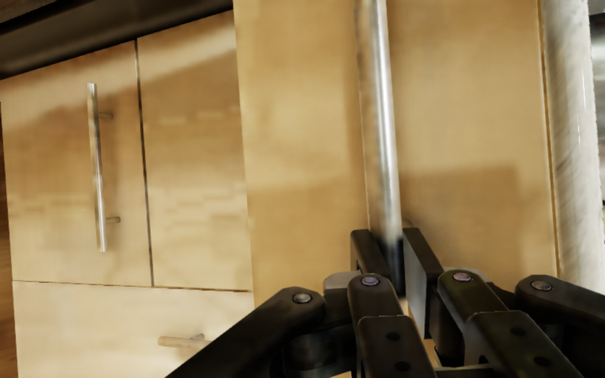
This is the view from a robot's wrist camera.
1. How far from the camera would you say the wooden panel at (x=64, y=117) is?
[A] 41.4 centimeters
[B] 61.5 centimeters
[B]
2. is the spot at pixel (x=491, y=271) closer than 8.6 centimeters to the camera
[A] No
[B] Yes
[A]
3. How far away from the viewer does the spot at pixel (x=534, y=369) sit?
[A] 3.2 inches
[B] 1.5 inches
[A]
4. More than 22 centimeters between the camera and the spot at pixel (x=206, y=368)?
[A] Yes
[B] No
[B]
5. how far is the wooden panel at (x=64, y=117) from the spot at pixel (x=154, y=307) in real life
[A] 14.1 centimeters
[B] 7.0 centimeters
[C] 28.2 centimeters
[C]
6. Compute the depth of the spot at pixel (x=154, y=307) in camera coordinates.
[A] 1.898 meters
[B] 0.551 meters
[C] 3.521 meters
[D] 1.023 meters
[B]
